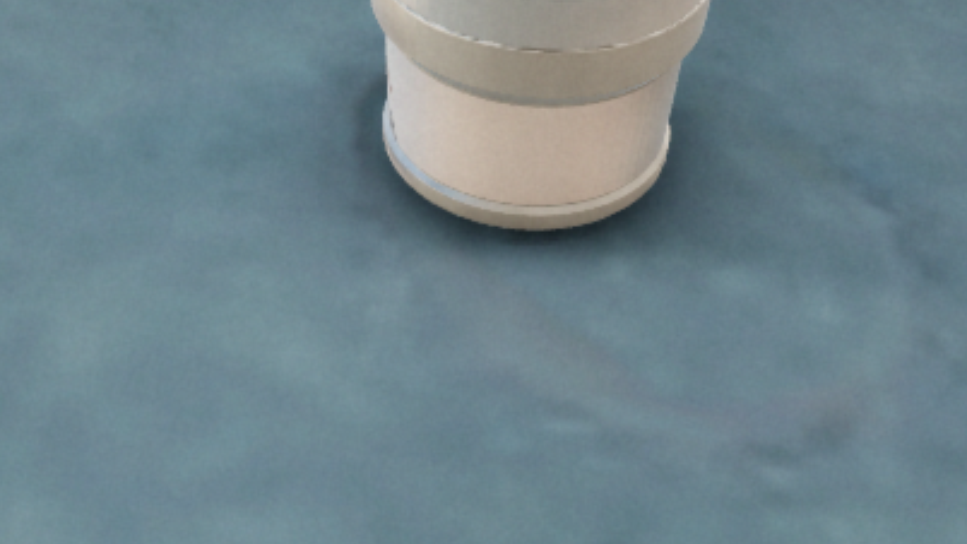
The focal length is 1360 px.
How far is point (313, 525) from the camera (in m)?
0.18
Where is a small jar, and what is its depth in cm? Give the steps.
Position in the image: (590, 121)
Edges: (387, 81), (670, 111)
Size in the image = √((670 - 387)² + (111 - 81)²) = 285 px
Actual size ≈ 4.4 cm
Depth = focal length × actual size / size in the image = 1360 × 4.4 / 285 = 21.0 cm
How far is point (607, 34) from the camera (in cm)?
18.8
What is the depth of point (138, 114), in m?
0.24
